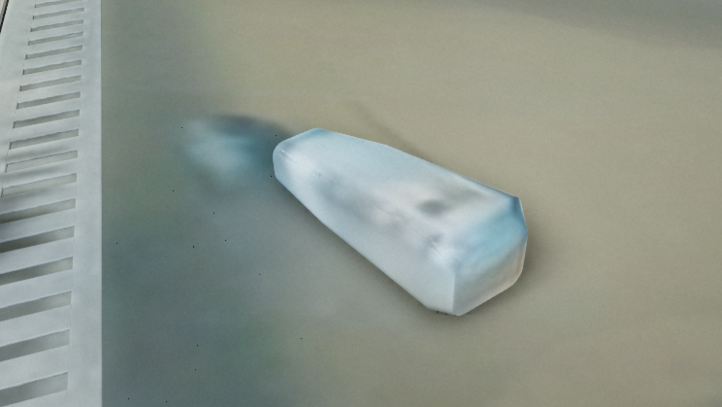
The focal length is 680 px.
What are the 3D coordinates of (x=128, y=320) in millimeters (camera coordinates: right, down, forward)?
(-50, 25, 148)

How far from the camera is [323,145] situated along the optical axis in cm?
16.7

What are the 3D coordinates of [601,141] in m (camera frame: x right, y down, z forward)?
(0.066, -0.017, 0.188)

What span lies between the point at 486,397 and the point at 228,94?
132mm

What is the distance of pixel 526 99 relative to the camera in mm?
206

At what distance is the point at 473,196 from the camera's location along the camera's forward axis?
14.1 cm

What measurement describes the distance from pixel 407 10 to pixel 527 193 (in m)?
0.11

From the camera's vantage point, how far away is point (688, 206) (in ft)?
0.54

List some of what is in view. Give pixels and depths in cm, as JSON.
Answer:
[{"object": "pale blue block", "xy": [443, 266], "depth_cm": 13.3}]

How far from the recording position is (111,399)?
0.13m

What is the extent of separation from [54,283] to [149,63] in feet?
0.34

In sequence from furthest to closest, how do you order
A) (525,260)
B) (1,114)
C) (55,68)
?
(55,68) > (1,114) > (525,260)

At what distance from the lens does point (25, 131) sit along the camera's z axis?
0.21 m

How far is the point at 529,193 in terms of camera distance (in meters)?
0.17

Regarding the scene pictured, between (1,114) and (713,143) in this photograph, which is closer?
(713,143)

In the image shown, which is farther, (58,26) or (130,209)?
(58,26)

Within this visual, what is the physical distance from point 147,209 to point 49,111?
0.07 metres

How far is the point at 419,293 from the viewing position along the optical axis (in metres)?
0.14
